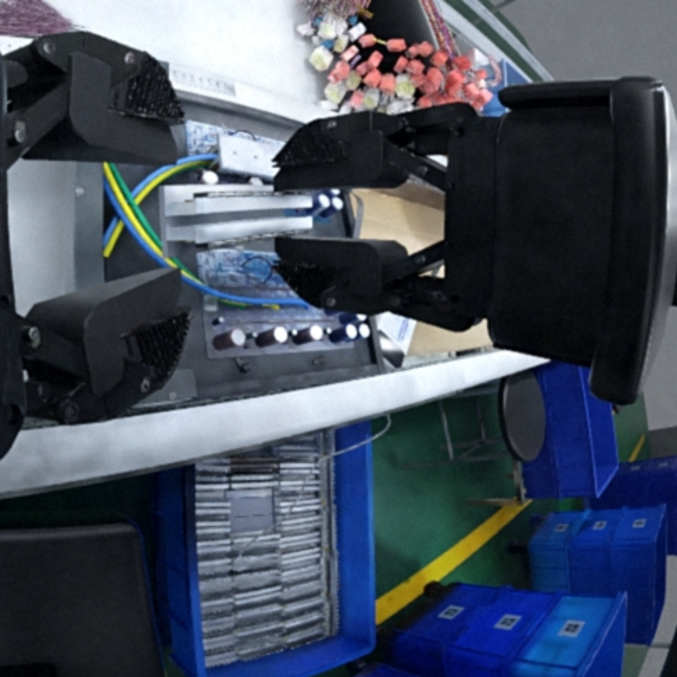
the depth at the heat sink at 214,218?
A. 17.1 cm B. 24.4 cm C. 34.8 cm D. 49.7 cm
B.
please estimate depth for the point at 131,494
A. 92.4 cm B. 187.4 cm
A.
Quick one: depth of the point at 519,319?
A. 3.8 cm B. 1.3 cm C. 6.6 cm D. 2.2 cm
C.
